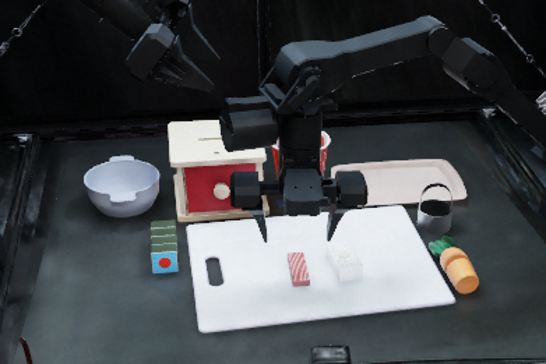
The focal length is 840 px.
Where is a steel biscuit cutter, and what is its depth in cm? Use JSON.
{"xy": [434, 209], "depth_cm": 139.5}
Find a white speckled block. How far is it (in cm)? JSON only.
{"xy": [352, 267], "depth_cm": 122.2}
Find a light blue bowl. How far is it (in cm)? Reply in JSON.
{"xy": [120, 179], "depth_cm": 142.9}
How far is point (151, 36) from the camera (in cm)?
94.3
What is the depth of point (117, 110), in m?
1.59
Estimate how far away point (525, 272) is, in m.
1.28
